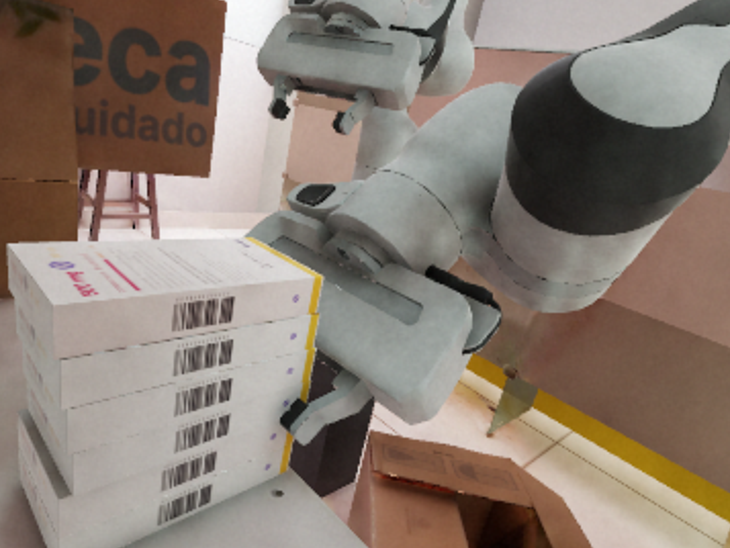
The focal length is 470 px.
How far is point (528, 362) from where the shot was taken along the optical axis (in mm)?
1347

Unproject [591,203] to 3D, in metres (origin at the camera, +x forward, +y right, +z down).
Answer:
(0.230, 0.108, -0.033)

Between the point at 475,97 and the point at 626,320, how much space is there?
1014 millimetres

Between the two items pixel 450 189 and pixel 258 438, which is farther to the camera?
pixel 450 189

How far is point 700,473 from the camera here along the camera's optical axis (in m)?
1.077

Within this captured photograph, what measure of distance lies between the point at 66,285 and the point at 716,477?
133.2 cm

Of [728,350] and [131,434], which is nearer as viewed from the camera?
[131,434]

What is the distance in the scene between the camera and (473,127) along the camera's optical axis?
333 millimetres

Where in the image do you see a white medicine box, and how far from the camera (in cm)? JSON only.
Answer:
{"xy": [119, 495], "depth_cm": 20.9}

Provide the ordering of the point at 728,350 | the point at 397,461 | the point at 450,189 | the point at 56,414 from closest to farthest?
the point at 56,414 < the point at 450,189 < the point at 397,461 < the point at 728,350

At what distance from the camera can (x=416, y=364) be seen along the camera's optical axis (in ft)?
0.815

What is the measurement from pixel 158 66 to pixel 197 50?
0.164 ft

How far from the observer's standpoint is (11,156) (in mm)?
393

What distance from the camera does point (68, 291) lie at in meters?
0.174

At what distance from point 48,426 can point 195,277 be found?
94 millimetres

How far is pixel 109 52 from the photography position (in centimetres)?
47.3

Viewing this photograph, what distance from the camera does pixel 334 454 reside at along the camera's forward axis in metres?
1.038

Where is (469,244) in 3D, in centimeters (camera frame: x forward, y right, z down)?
(33.7, 7.3, -2.0)
